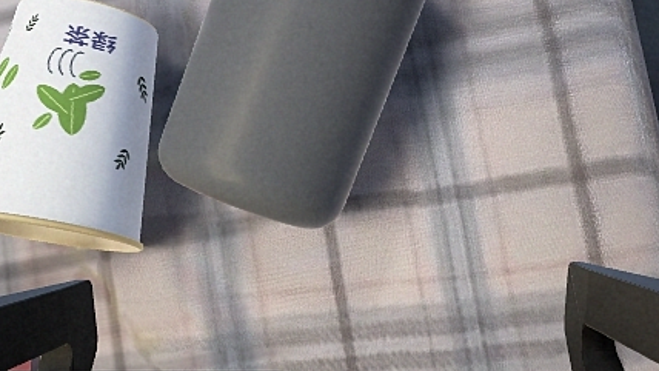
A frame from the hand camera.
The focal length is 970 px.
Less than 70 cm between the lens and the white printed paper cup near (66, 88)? yes
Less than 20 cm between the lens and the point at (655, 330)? yes
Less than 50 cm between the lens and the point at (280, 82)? yes
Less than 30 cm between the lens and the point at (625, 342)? yes
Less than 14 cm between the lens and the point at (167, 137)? no
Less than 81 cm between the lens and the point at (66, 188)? yes
